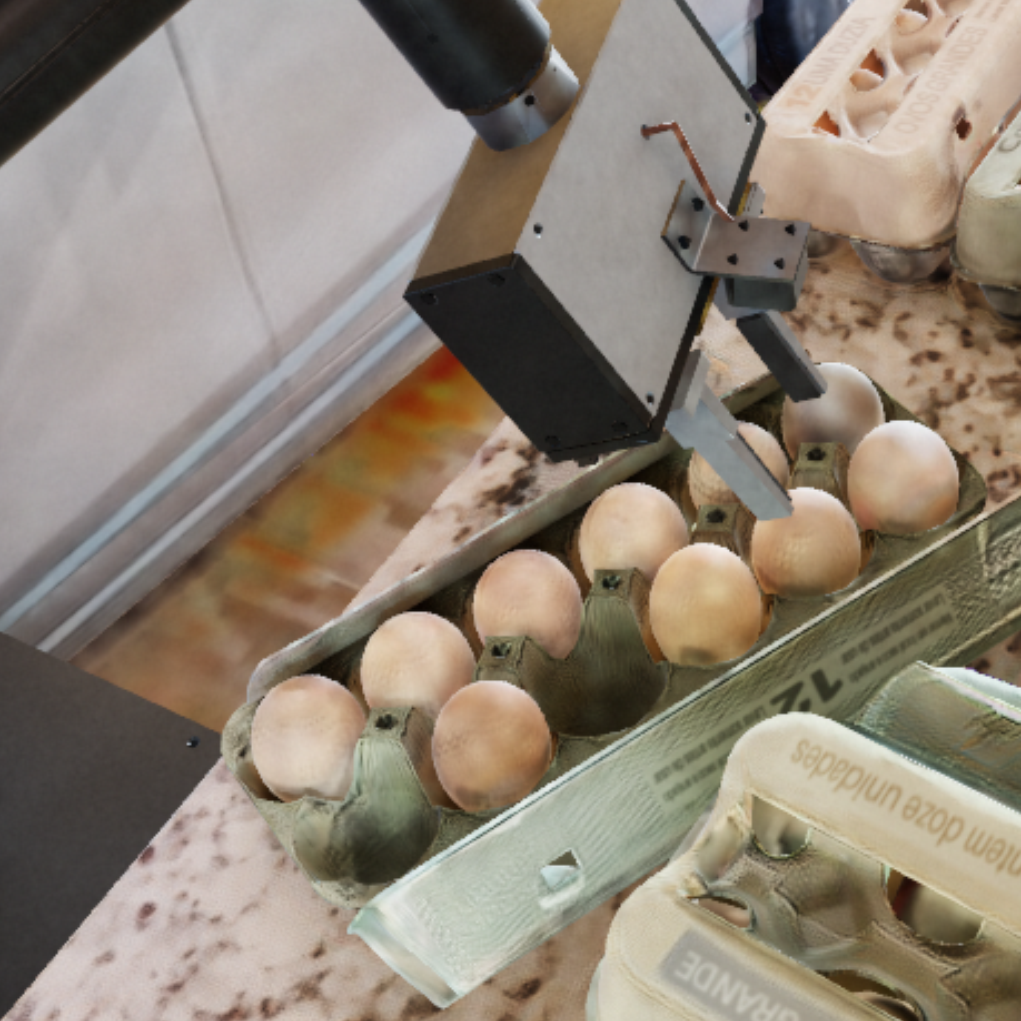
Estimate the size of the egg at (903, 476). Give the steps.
Real size ≈ 4.4 cm
Edge pixels: (903, 420), (903, 533)
Size in pixels = 533 − 420 = 113 px
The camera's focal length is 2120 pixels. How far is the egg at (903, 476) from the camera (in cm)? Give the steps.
Distance = focal length × real size / size in pixels = 2120 × 4.4 / 113 = 82.5 cm
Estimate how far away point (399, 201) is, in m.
1.896
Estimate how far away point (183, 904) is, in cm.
77.1
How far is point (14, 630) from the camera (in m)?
1.755
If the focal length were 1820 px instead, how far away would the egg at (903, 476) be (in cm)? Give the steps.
Distance = focal length × real size / size in pixels = 1820 × 4.4 / 113 = 70.9 cm
